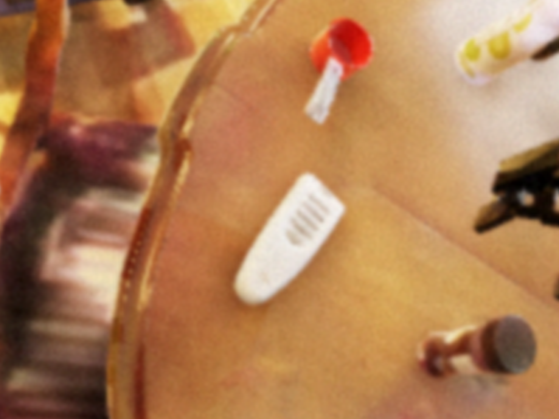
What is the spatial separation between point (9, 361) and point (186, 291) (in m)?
0.305

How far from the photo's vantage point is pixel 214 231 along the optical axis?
664 millimetres

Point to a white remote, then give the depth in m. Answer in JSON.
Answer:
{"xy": [273, 260], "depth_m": 0.652}

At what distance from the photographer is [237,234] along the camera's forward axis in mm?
673

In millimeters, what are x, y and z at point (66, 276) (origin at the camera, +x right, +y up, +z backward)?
(-230, -75, -891)

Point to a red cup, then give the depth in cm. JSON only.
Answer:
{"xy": [352, 54], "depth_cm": 77.2}

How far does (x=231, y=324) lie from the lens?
25.59 inches

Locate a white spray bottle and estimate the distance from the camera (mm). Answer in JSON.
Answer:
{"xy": [504, 43], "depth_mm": 773}

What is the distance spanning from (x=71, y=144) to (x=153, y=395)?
1.367ft

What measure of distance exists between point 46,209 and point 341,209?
37.0 centimetres

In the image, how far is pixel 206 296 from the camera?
2.121 ft

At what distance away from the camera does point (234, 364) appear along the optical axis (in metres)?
0.642

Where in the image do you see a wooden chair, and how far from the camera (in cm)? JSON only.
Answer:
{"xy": [51, 271], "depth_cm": 88.7}

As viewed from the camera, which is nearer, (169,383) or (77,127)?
(169,383)

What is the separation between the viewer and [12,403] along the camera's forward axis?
839 millimetres

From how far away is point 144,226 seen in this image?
646mm

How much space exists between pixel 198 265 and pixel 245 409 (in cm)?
12.3

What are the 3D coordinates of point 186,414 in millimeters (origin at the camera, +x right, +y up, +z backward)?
(-70, -160, -615)

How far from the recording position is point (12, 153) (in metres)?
0.868
